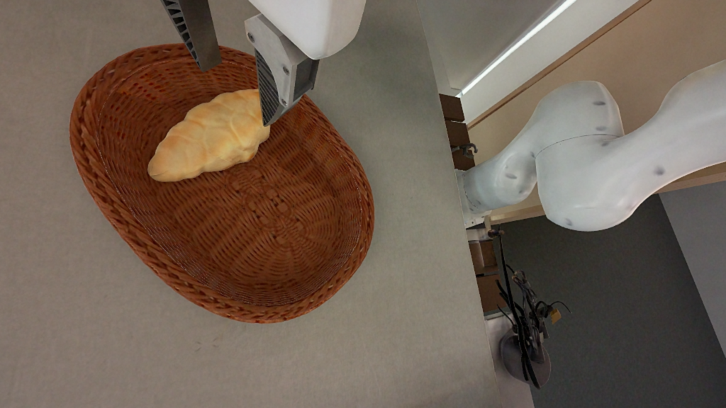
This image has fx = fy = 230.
**How much more remote from the camera is the point at (x=461, y=61) than the point at (x=376, y=184)? I need it in m. A rough figure will do.**
0.74 meters

**Q: distance between the bread at pixel (x=193, y=141) and the point at (x=348, y=294)? I need it in m. A rough figure will do.**
0.28 meters

**how far away is the bread at pixel (x=193, y=141) from the camera in this shot
I need it in m. A rough figure will do.**
0.27 meters

**Say how far the point at (x=159, y=389) is from the point at (x=196, y=265). I need it in m. A rough figure will do.**
0.13 meters

**Which lies at a shorter distance from the camera: the point at (x=374, y=49) or the point at (x=196, y=265)?**
the point at (x=196, y=265)

**Estimate how far from the lens the point at (x=159, y=389) is. I need it in m. A rough figure will do.**
0.24 meters

**In the actual world, the point at (x=374, y=49) is how far from the point at (x=102, y=330)? I need it in m. A rough figure will do.**
0.57 meters

**distance camera the point at (x=348, y=294)
I need it in m. A rough figure will do.**
0.33 meters

